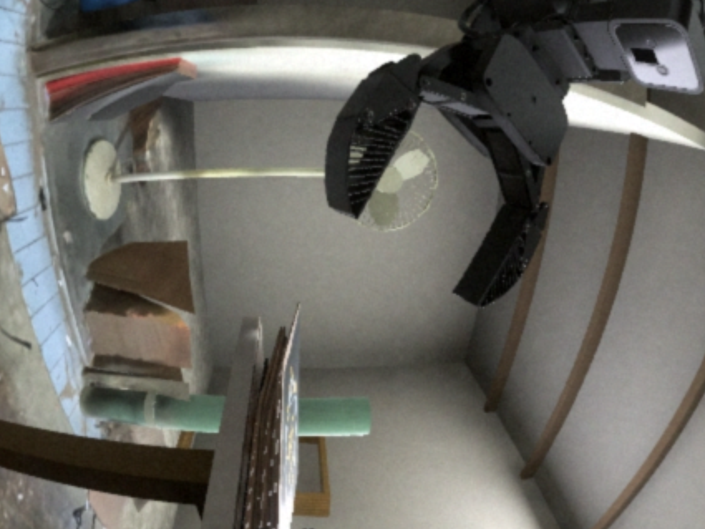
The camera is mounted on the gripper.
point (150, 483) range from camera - 325 mm
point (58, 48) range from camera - 784 mm
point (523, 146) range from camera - 208 mm
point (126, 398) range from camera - 1197 mm
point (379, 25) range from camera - 942 mm
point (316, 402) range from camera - 1335 mm
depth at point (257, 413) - 273 mm
